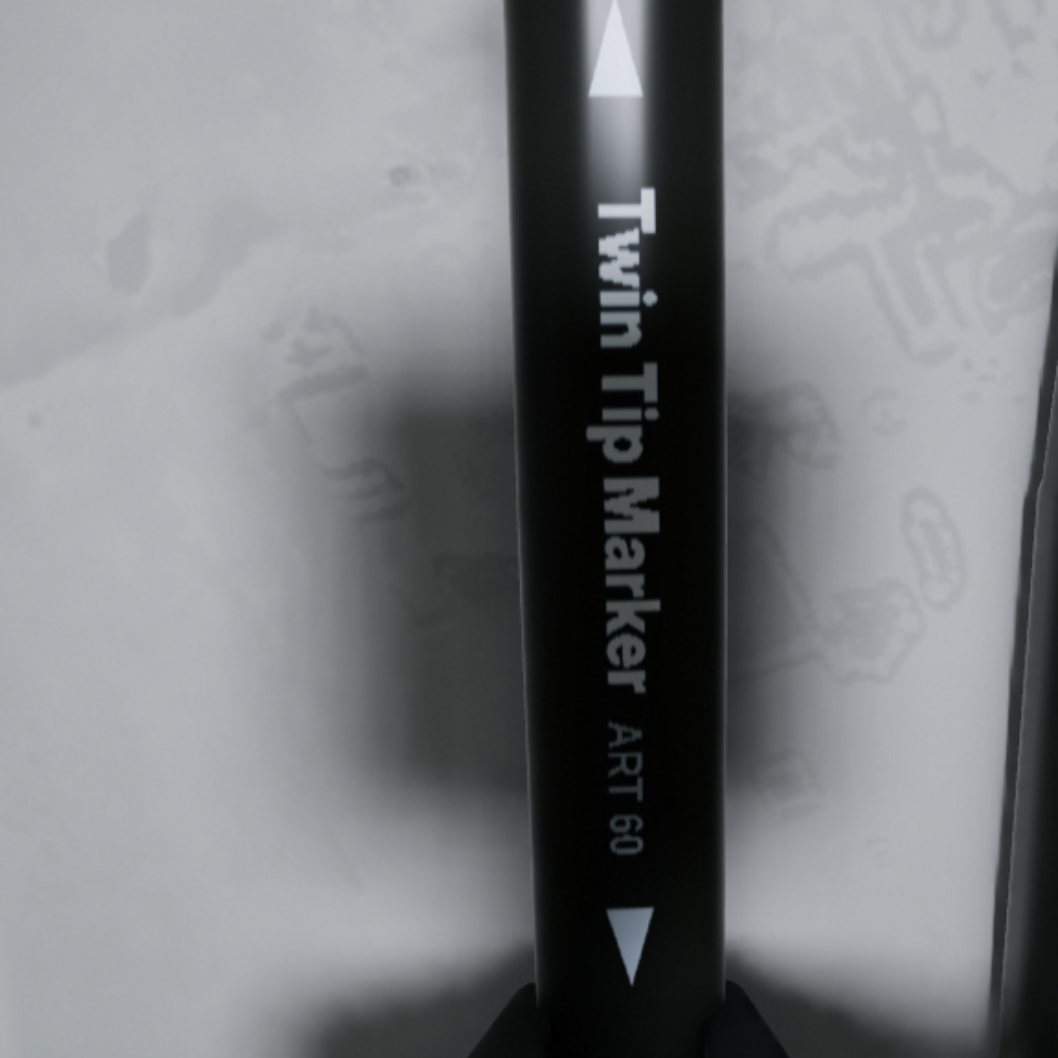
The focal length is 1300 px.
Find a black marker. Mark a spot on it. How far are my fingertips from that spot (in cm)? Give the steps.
Where the fingertips would meet: pixel (630, 1040), depth ≈ 10.9 cm
Black marker: pixel (614, 157), depth ≈ 8.4 cm
Ahead = object depth - fingertip depth = 8.4 - 10.9 = -2.5 cm
Right of the fingertips ≈ 0.0 cm
Down from the fingertips ≈ -6.7 cm
Straight-line distance = √(ahead² + right² + down²) = √((-2.5)² + 0.0² + (-6.7)²) = 7.2 cm
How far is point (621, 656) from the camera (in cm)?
9.0
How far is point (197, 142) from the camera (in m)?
0.105
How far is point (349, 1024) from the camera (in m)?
0.121
